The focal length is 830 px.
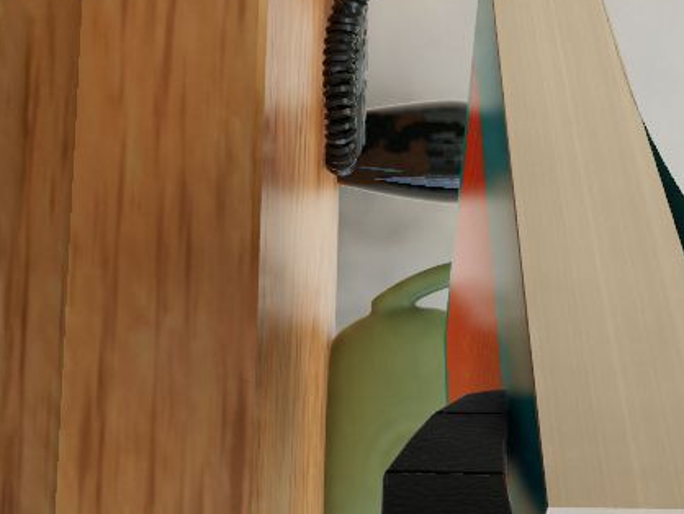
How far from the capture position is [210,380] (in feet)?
0.702

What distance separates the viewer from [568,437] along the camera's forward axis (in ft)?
0.390

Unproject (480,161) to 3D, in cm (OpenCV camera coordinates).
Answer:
(3.4, -2.4, 19.9)

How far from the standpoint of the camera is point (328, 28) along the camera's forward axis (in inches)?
15.97

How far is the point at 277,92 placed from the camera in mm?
238

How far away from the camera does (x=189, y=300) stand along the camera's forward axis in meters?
0.214

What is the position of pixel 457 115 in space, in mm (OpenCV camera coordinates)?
(76, -94, 533)

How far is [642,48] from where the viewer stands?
2.077 feet

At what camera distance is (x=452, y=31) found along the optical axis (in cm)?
64.0

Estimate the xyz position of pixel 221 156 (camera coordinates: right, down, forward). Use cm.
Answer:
(-3.0, -2.6, 21.2)

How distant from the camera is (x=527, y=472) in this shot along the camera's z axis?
0.423 ft

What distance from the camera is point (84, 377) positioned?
0.707ft
